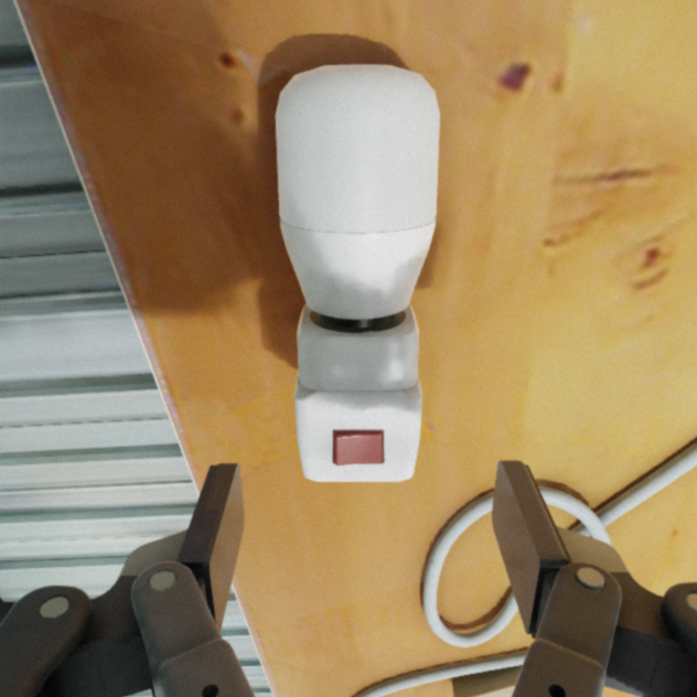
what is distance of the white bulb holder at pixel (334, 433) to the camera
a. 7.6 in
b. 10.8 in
a. 7.6 in
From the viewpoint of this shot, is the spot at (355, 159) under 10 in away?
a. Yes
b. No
a. Yes
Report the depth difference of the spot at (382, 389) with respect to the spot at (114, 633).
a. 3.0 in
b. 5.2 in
a. 3.0 in
